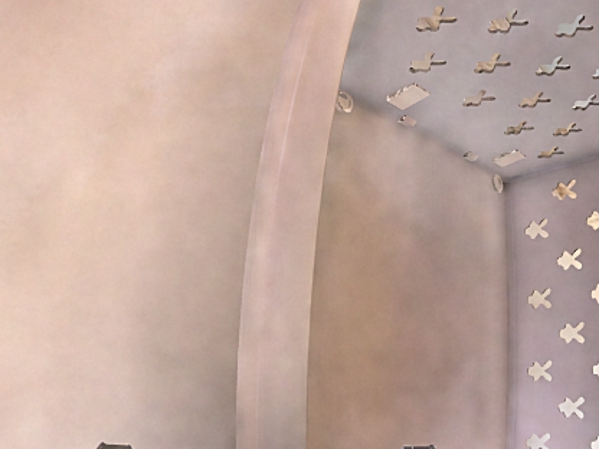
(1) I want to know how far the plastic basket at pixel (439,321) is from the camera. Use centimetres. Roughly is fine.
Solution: 32 centimetres
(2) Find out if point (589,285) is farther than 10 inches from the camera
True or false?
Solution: True
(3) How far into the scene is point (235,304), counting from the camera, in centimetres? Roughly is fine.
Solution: 25 centimetres
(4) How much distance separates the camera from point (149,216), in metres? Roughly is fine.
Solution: 0.23 metres
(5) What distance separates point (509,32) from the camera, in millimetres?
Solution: 244 millimetres
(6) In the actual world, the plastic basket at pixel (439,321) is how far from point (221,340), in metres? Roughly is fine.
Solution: 0.14 metres
